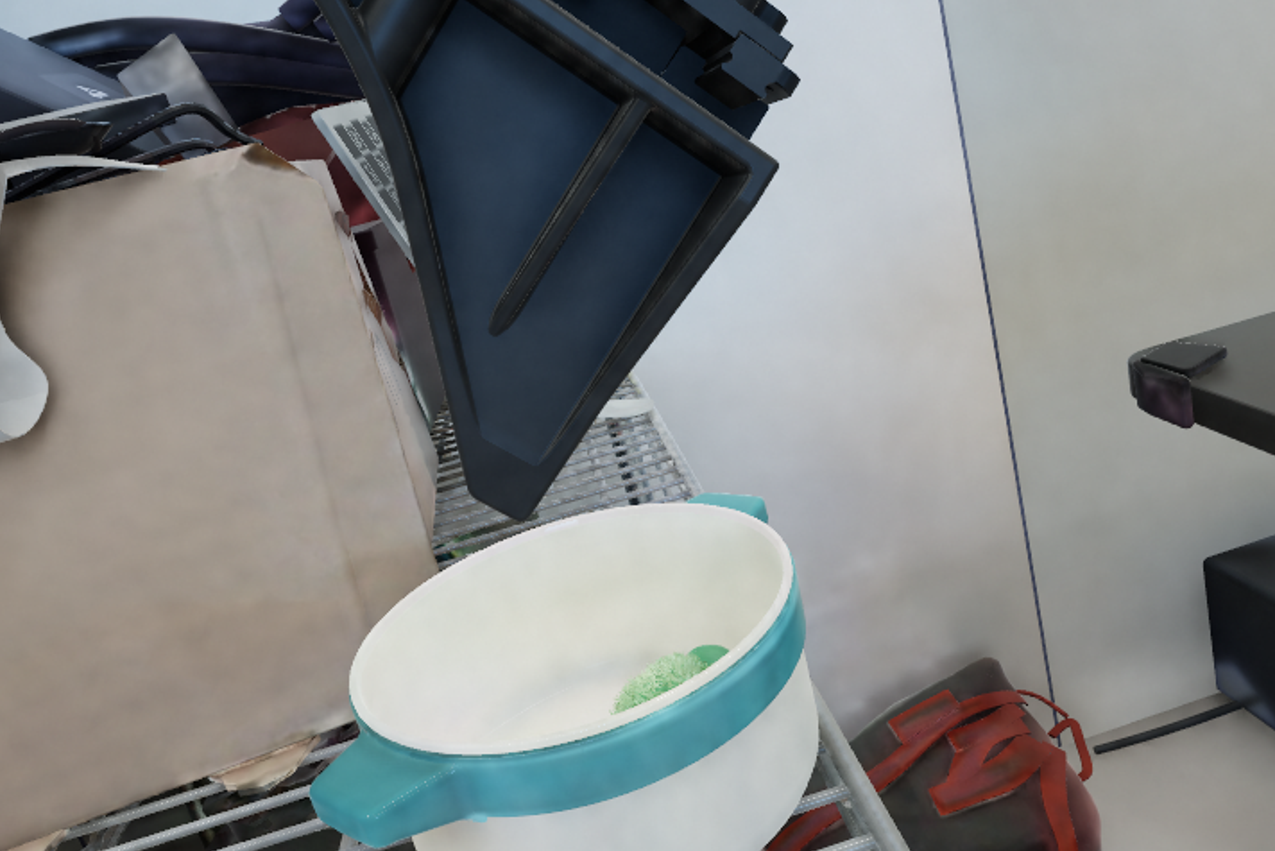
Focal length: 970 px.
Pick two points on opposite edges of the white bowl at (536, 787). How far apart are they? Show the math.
Real size ~ 12.0 cm
Opposite edges: (329, 764), (811, 683)
Apparent size = sqrt((811 - 329)**2 + (764 - 683)**2) = 489 px
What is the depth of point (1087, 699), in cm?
124.5
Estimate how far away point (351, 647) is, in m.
0.352
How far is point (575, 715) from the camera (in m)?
0.321
